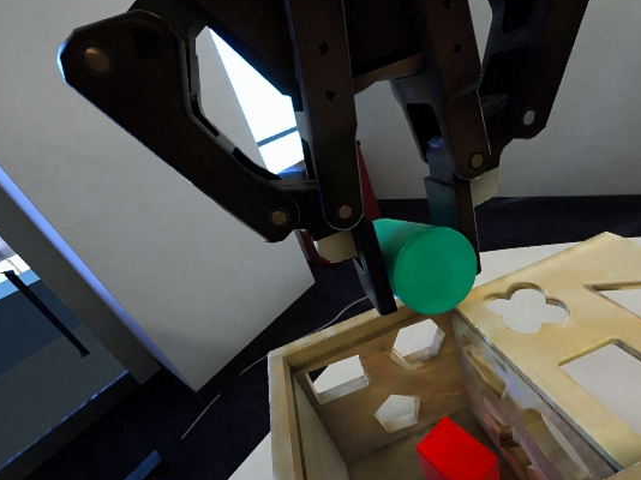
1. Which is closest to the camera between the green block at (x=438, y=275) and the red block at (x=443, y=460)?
The green block
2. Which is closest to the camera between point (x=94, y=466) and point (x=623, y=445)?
Point (x=623, y=445)
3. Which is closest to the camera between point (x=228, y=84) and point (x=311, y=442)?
Point (x=311, y=442)
